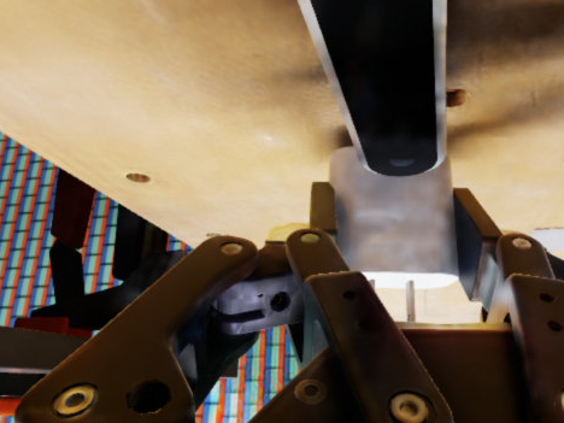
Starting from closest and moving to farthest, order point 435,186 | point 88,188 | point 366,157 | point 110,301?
point 366,157
point 435,186
point 110,301
point 88,188

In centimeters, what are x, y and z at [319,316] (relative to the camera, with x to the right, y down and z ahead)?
(0.7, 2.0, 9.0)

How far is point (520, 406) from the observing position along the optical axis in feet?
0.239

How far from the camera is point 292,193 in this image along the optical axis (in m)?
0.216

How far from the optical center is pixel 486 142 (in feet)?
0.531

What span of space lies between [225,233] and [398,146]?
0.175 metres

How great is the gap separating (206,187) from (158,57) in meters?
0.088

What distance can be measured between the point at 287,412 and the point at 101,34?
0.330 ft

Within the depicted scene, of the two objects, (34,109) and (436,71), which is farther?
(34,109)

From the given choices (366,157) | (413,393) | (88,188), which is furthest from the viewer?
(88,188)

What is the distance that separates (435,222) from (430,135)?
0.144 feet

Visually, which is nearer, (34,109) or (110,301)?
(34,109)

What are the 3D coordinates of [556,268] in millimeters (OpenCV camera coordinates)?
(71, 15, 115)

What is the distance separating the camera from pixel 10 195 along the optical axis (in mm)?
1284

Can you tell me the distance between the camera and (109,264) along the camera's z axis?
1141mm

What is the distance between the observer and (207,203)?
0.761 feet

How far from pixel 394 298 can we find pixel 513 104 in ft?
1.109

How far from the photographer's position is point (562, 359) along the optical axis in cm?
7.3

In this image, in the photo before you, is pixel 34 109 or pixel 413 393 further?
pixel 34 109

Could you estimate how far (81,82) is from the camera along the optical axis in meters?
0.146

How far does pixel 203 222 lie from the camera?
259 millimetres

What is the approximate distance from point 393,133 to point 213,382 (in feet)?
0.227

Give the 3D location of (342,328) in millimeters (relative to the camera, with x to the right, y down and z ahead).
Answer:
(11, 20, 82)
